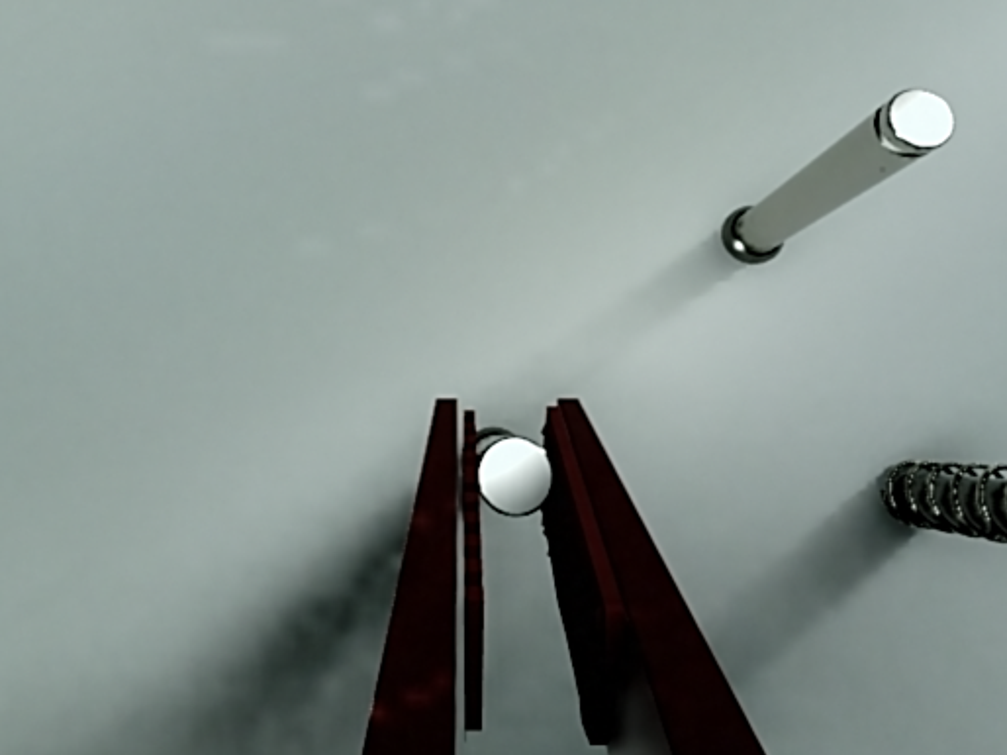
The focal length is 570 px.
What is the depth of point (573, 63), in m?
0.17
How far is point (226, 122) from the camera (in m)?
0.16
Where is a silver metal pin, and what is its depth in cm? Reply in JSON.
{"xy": [506, 489], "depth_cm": 8.4}
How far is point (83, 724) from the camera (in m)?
0.13
